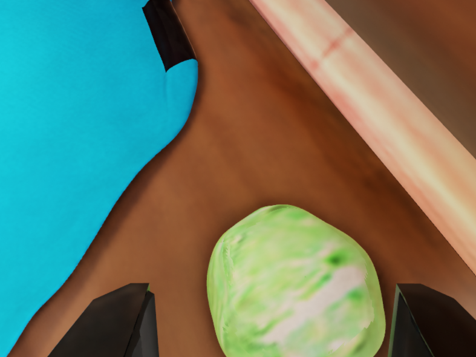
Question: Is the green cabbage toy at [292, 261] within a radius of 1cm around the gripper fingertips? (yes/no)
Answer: No

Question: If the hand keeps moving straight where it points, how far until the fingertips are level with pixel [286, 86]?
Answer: 12.9cm

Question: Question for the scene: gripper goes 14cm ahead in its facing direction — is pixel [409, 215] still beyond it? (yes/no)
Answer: No

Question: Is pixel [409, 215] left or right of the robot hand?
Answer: Right

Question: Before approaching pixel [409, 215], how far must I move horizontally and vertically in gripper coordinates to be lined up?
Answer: Right by 6.0cm, down by 1.2cm

